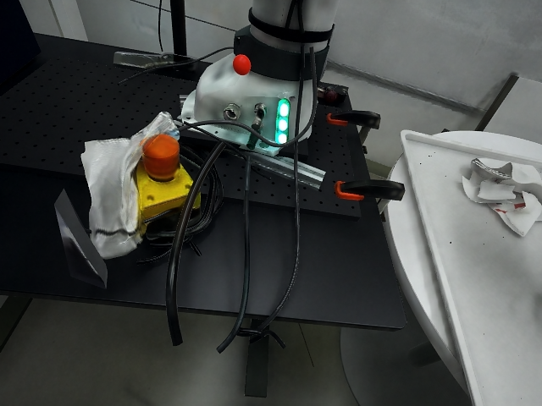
Give me the range from the camera to the white towel @ (521, 185). Tell me briefly.
=> I'd say 60.3 cm.
Tell me if the cable @ (245, 287) is beyond 20 cm from the camera. (yes/no)
=> Yes
I want to know how far the spot at (225, 258) is from the camera. Tell me briefly.
=> Estimated at 36.2 cm.
Quick check: how far is the spot at (479, 309) from the white towel @ (521, 185)? Tell me briefly.
=> Just about 32.2 cm.
Which lies at the greater depth: the spot at (191, 200) or the spot at (443, 106)? Tell me briefly.
=> The spot at (443, 106) lies farther out.
